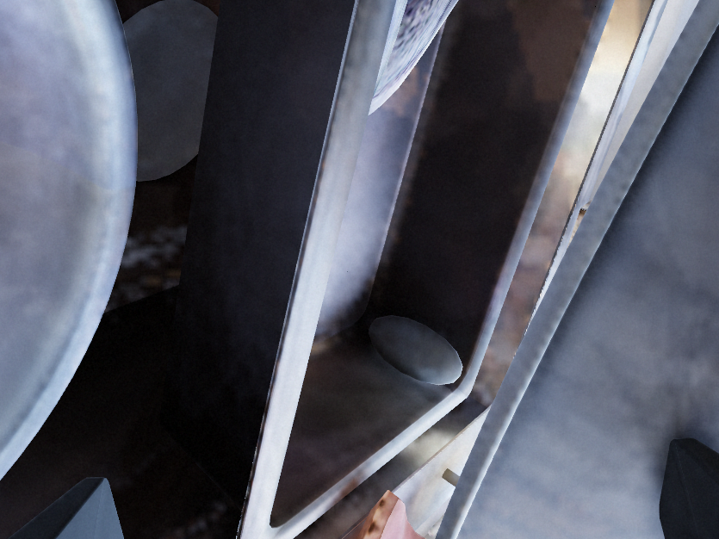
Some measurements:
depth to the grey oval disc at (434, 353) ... 0.525 m
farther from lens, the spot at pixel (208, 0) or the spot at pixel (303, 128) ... the spot at pixel (208, 0)
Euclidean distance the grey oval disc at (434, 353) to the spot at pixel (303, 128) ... 0.243 m
